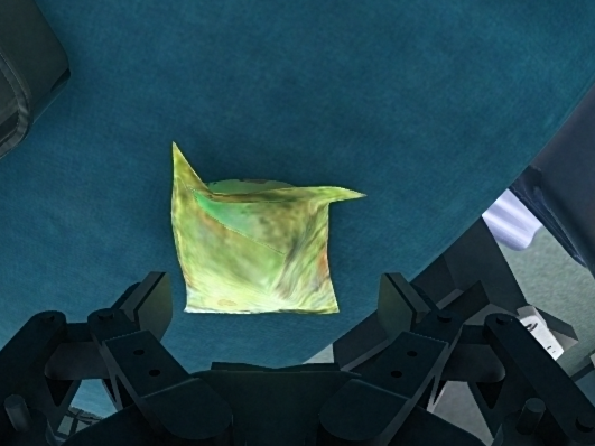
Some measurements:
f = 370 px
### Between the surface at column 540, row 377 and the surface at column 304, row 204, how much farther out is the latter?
Looks like 8.1 centimetres.

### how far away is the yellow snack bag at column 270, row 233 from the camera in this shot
13.8 centimetres, roughly.

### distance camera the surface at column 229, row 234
It's roughly 13.9 centimetres from the lens.

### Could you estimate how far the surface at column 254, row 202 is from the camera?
Estimated at 14.9 centimetres.

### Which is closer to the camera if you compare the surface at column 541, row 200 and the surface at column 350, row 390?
The surface at column 350, row 390 is nearer.

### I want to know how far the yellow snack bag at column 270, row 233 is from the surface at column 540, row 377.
Best guess: 10.3 centimetres.

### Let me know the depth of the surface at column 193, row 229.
Maybe 14.8 centimetres.

